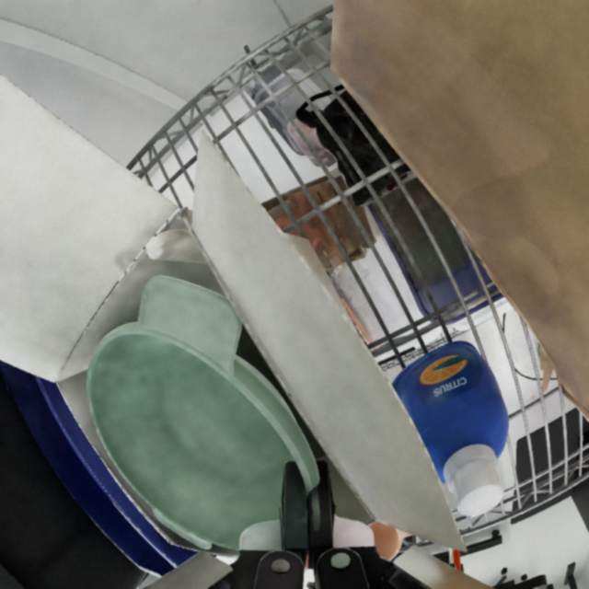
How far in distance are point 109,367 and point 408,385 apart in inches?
6.60

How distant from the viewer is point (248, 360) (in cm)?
12.5

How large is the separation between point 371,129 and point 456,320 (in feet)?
1.340

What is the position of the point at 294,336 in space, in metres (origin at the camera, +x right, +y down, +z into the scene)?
(0.000, 0.009, 0.061)

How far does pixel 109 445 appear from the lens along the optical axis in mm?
121

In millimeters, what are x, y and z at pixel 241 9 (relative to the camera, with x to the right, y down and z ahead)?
(-152, -819, 525)

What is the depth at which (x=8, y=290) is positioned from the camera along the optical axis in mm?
75

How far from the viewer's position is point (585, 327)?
90 millimetres

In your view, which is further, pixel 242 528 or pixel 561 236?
pixel 242 528

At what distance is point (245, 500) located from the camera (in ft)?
0.408

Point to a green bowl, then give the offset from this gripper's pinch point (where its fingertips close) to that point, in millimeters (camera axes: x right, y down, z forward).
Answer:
(161, 423), offset (-81, 5, 46)

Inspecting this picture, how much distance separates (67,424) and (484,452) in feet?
0.783

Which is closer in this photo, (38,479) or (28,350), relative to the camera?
(28,350)

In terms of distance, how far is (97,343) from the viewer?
12.3cm

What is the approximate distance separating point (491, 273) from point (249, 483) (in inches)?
7.83

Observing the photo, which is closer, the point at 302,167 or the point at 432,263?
the point at 432,263

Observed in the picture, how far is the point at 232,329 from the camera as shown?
8.0 centimetres

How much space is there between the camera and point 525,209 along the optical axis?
0.319ft
